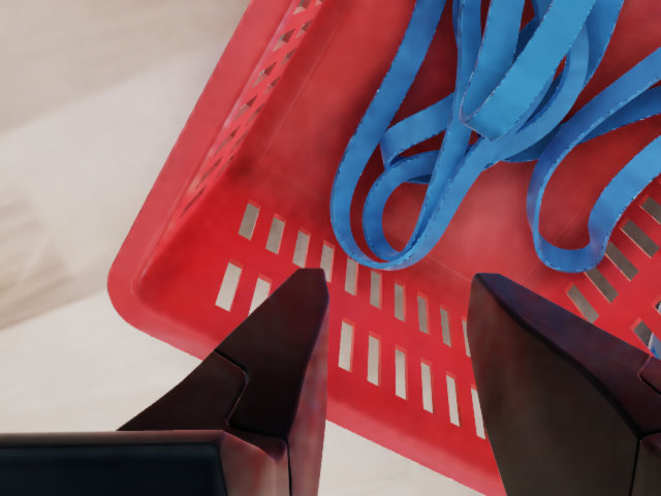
(1) Camera-to-blue rubber ring @ (453,191) range (cm)? Return JSON.
Solution: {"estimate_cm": 15.6}
(2) Which is the more distant of pixel (46,236) and pixel (637,375)? Return JSON.
Solution: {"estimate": "pixel (46,236)"}
(3) Would pixel (631,1) be more than 30 centimetres from the camera in this shot? Return JSON.
Solution: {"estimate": false}
(4) How far back from the lens is pixel (597,421) (cm)? Return JSON.
Solution: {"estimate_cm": 6.8}
(5) Depth of pixel (294,223) from the viewer (cm)? Return JSON.
Solution: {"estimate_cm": 17.5}
(6) farther from camera: pixel (525,381) than pixel (120,146)? Return JSON.
Solution: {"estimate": false}
(7) How long would a straight line from the blue rubber ring @ (453,191) to pixel (525,381) be (cm)? Return JSON.
Solution: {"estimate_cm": 7.5}
